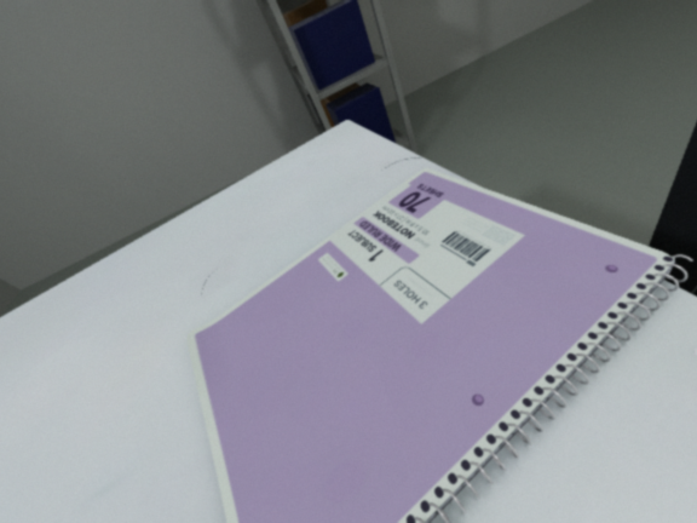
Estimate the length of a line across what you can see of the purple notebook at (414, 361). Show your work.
Real size ≈ 26.3 cm
Endpoints: (221, 497), (602, 230)
Size in pixels = √((602 - 221)² + (497 - 230)²) = 465 px
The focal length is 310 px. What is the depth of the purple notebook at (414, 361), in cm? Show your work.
Distance = focal length × real size / size in pixels = 310 × 26.3 / 465 = 17.5 cm
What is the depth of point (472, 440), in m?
0.140
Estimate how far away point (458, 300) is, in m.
0.191
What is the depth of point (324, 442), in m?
0.161
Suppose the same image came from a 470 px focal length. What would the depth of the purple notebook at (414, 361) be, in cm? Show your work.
Distance = focal length × real size / size in pixels = 470 × 26.3 / 465 = 26.6 cm
